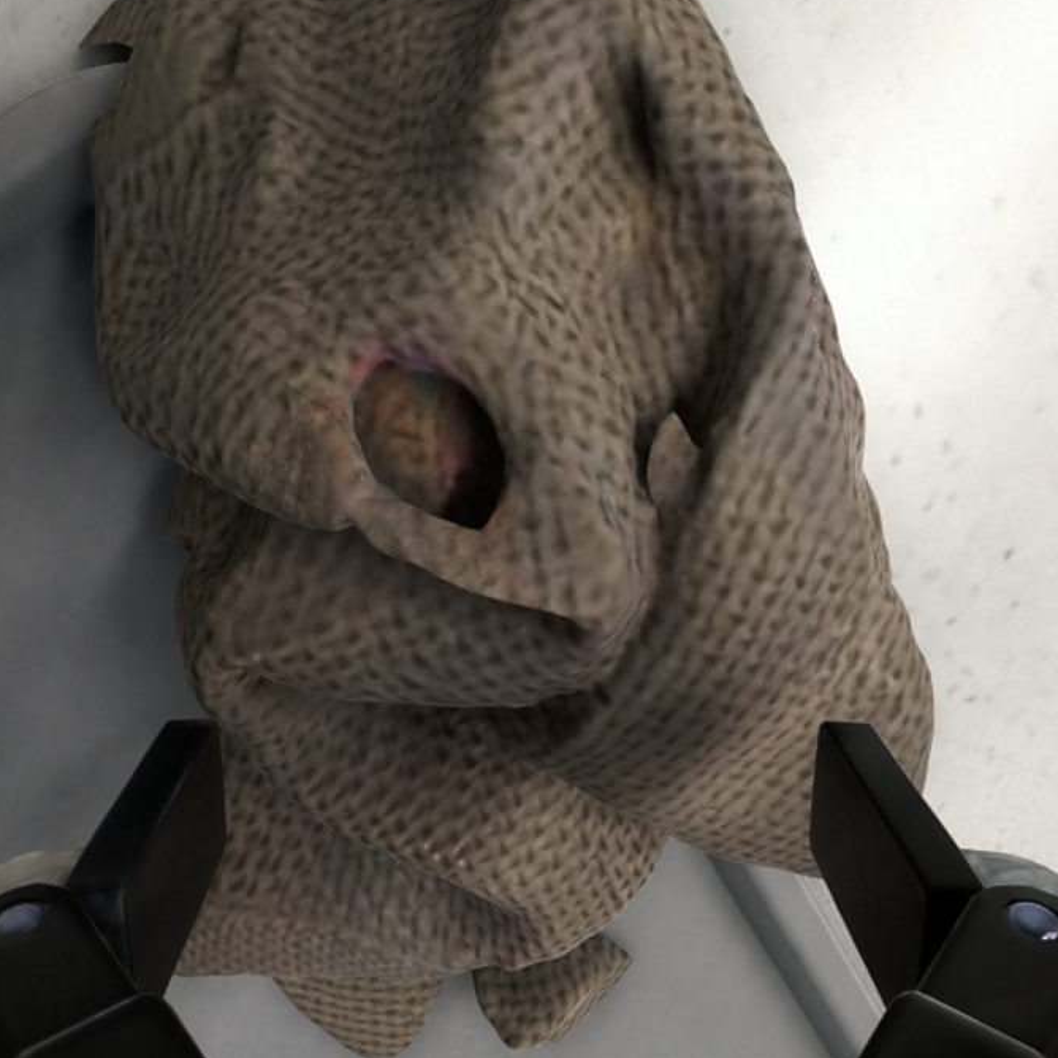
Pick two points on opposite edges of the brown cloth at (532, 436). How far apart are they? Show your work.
Real span ≈ 13.0 cm
Endpoints: (177, 480), (861, 397)
Span in pixels = √((861 - 177)² + (480 - 397)²) = 689 px
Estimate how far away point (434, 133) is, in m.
0.16
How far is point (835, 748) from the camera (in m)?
0.13
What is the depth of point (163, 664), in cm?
24.3
